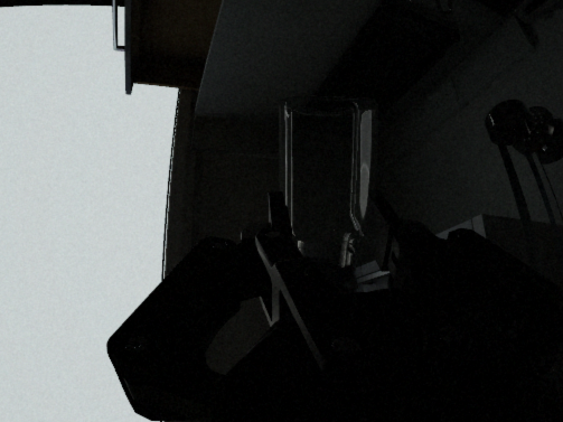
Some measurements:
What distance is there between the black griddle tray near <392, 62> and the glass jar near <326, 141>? About 79.6 cm
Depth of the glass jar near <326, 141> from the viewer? About 14.1 cm
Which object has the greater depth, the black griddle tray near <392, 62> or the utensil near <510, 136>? The black griddle tray
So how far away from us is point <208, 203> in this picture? About 99.6 cm
